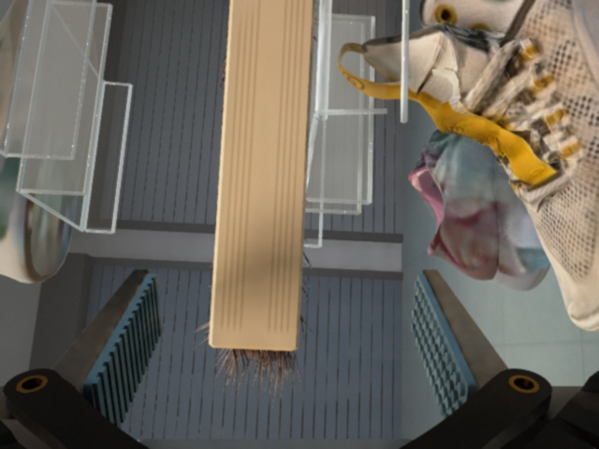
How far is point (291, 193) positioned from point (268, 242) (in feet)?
0.067

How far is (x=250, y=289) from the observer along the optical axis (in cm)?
20.9

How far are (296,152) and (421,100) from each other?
0.092 metres

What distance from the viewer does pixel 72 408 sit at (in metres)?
0.112

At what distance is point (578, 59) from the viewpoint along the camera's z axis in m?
0.240

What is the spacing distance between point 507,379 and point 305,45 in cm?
14.7

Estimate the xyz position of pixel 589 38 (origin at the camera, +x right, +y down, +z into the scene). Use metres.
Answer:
(0.122, -0.078, 0.240)

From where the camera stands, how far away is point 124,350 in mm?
152

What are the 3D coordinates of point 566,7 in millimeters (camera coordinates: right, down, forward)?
(113, -92, 242)

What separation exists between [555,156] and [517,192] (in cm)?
4.3

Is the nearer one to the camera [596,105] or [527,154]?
[596,105]

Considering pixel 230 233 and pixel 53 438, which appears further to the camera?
pixel 230 233

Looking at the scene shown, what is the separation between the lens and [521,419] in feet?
0.360

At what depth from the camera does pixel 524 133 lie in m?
0.270

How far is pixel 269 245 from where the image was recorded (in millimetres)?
211

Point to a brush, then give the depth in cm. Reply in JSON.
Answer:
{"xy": [259, 291], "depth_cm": 20.9}

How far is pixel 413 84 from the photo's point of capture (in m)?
0.264

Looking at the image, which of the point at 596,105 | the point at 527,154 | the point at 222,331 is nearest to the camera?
the point at 222,331
